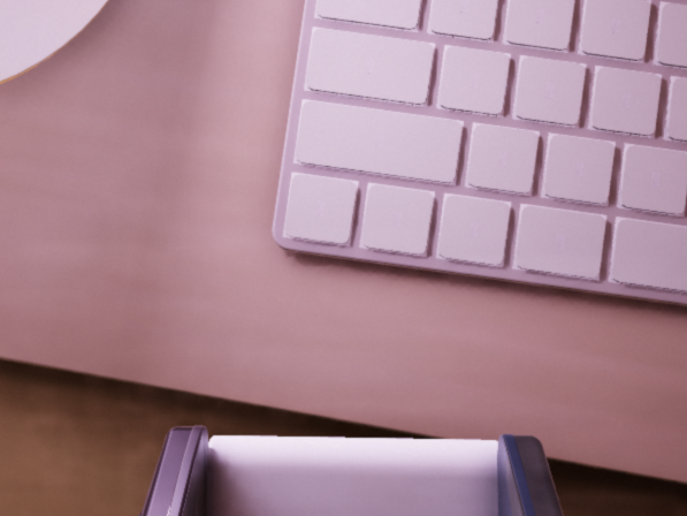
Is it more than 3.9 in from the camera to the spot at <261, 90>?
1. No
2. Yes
2
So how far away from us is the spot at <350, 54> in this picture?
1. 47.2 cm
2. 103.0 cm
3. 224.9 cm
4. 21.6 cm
4
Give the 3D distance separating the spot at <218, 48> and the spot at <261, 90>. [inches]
0.6 in
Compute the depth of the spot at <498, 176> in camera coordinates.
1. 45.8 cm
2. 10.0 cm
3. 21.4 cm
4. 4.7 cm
3
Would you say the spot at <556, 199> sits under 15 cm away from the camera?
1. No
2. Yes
1
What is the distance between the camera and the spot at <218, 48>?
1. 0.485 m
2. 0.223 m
2
